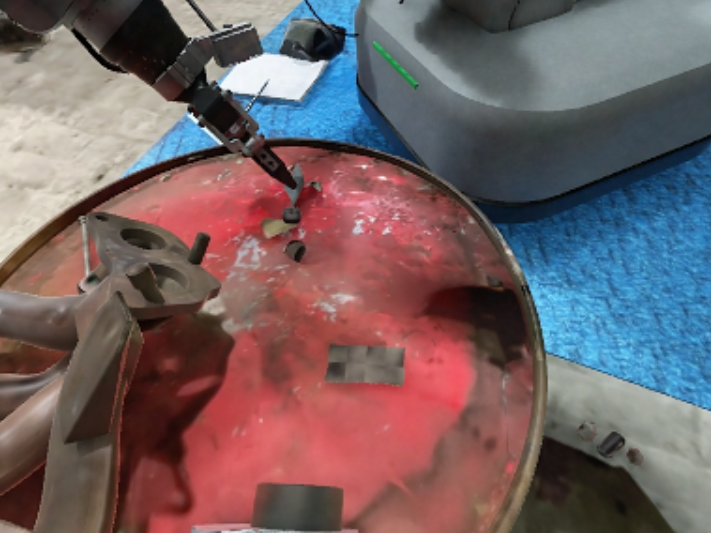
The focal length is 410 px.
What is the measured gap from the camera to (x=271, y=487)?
23.6 centimetres

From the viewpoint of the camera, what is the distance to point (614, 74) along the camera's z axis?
21.73 inches

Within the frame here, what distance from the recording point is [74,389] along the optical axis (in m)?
0.234

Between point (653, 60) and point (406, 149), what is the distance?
14.75 inches

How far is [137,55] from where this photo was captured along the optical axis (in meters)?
0.347

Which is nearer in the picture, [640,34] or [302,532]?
[302,532]

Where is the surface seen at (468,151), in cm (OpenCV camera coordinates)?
(16.7, -16.9, 60.9)

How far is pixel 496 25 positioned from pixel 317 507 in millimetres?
664

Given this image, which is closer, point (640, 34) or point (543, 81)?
point (543, 81)

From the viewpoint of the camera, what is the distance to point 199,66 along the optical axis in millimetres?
370

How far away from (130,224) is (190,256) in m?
0.067

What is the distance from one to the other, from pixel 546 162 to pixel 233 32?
0.439 m

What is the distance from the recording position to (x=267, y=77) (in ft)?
3.458

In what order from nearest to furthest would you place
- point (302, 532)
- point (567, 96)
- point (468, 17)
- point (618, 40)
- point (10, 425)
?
point (302, 532) → point (10, 425) → point (567, 96) → point (618, 40) → point (468, 17)

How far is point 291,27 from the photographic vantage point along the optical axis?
3.508ft

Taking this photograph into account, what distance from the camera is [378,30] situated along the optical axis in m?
0.730

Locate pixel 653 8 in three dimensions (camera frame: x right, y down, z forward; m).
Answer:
(0.449, -0.386, 0.630)
